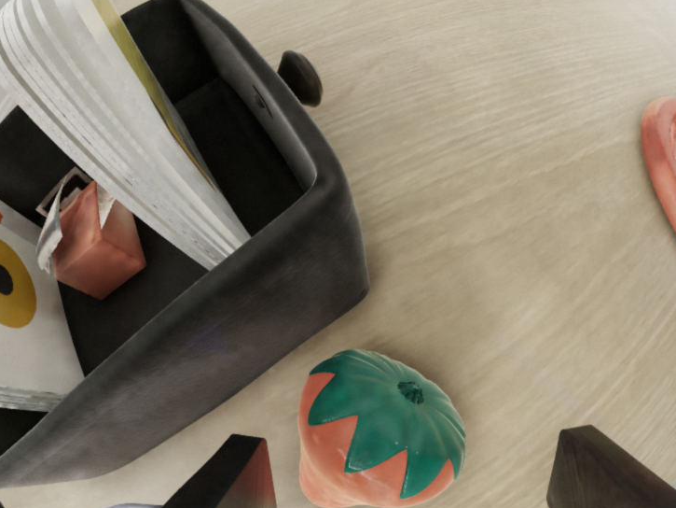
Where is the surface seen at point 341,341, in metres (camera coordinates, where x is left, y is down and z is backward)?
(-0.001, 0.029, -0.110)

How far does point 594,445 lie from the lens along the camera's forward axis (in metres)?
0.042

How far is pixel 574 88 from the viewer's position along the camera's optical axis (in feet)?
0.452

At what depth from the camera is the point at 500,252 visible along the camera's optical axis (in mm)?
113

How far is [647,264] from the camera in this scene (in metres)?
0.100

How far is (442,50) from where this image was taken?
156mm

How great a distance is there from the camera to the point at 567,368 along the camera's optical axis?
94mm

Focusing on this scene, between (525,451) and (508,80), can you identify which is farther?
(508,80)

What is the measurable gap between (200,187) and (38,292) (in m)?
0.112

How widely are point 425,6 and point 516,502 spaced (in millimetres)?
266

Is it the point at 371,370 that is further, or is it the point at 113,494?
the point at 113,494

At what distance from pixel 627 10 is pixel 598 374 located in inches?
13.10

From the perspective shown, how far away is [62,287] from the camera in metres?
0.123

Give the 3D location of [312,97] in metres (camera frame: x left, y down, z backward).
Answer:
(0.010, -0.052, -0.105)

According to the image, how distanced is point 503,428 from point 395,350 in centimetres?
4.5

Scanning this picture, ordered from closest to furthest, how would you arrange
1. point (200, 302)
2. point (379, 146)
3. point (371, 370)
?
point (200, 302)
point (371, 370)
point (379, 146)

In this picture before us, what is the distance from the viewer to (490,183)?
0.123 m
